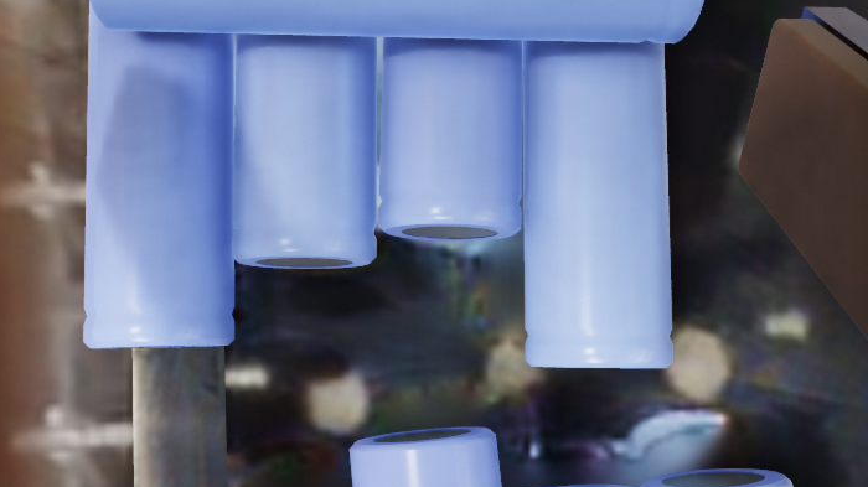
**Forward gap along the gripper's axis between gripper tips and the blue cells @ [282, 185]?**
Approx. 2 centimetres

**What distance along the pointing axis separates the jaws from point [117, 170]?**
Approx. 2 centimetres

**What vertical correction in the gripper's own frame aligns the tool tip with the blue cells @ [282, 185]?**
2 centimetres down

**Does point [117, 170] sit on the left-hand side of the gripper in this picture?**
Yes

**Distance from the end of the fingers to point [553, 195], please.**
Approx. 4 centimetres

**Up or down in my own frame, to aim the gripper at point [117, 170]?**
Down

